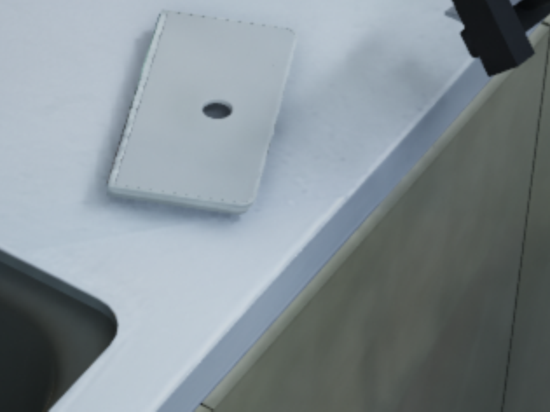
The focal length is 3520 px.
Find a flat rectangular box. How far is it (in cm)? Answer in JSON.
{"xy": [173, 156], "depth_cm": 240.2}
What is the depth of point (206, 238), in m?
2.380
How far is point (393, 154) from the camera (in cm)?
247.0
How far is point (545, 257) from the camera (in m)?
2.942
